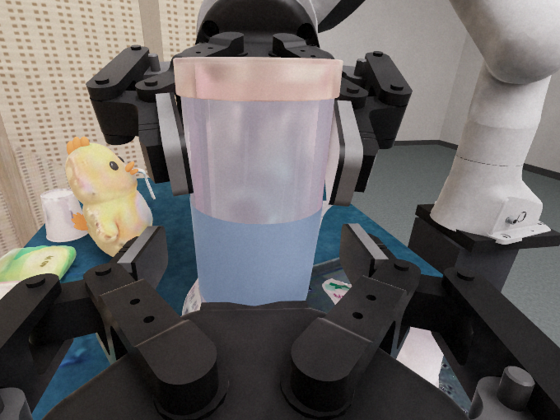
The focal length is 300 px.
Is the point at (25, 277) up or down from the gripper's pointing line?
down
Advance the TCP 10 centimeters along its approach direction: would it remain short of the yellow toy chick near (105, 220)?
yes
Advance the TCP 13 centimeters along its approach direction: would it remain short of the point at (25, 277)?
yes
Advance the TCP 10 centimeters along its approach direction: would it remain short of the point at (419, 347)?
no
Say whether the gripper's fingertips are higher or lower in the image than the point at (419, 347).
higher
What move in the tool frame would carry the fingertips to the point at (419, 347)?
14.5 centimeters right, 14.0 centimeters down, 6.6 centimeters forward
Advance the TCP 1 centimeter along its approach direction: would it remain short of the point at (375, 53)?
yes
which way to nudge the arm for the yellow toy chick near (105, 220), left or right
left
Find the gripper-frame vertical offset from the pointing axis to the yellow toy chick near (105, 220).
10.7 centimeters down
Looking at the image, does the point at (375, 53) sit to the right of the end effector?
yes
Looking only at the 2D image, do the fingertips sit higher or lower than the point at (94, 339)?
higher
